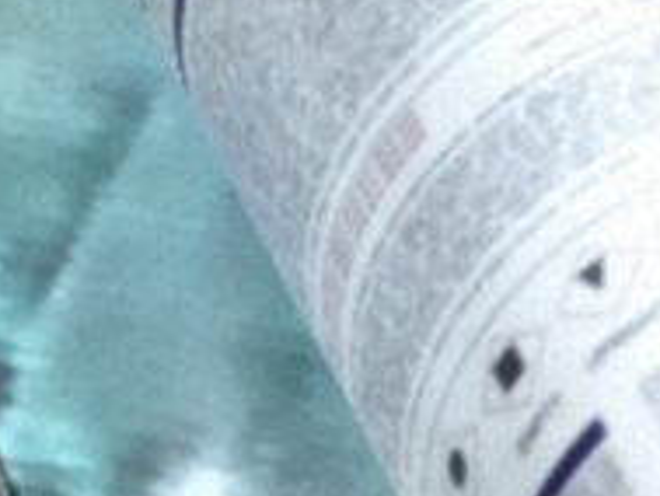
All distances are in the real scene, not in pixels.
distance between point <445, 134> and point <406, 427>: 0.025m
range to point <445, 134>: 0.604m
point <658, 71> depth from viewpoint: 0.597m
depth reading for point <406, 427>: 0.602m
